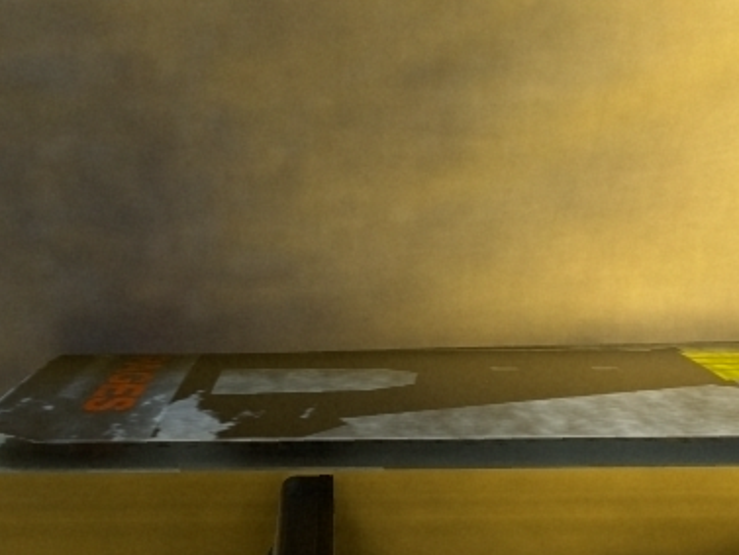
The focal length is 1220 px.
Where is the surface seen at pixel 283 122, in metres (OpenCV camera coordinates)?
(-0.013, -0.023, 0.184)

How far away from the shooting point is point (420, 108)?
18.8 centimetres

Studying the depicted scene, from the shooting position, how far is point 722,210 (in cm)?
21.2

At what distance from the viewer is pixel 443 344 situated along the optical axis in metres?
0.217

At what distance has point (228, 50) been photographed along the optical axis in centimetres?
17.3

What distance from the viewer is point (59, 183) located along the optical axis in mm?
185

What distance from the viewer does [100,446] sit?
16.4cm

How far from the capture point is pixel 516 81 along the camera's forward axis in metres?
0.187

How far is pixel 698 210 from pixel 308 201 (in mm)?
69

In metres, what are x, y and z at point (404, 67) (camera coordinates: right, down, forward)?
(0.005, -0.031, 0.185)

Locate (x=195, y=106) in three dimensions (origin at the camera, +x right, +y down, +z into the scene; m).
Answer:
(-0.025, -0.024, 0.177)

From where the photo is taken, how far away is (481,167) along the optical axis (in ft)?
0.630

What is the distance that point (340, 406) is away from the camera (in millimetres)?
168

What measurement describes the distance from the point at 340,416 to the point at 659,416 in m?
0.043

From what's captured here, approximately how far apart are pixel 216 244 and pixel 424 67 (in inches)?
1.65
